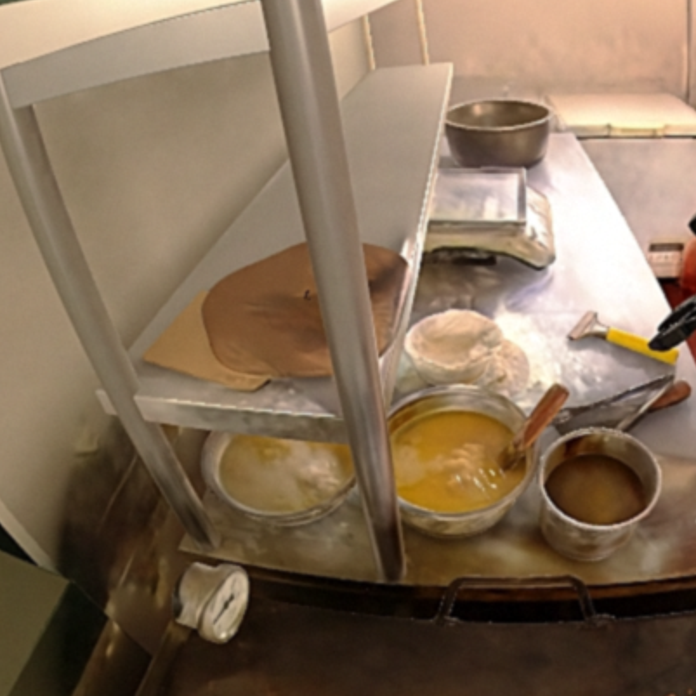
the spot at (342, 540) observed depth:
712 mm
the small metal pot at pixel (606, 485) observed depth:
638 mm
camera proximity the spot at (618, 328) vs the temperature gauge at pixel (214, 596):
the temperature gauge at pixel (214, 596)
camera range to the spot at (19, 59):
500 mm
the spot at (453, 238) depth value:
1159 mm
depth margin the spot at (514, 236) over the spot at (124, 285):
345 mm
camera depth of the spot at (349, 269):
372 mm
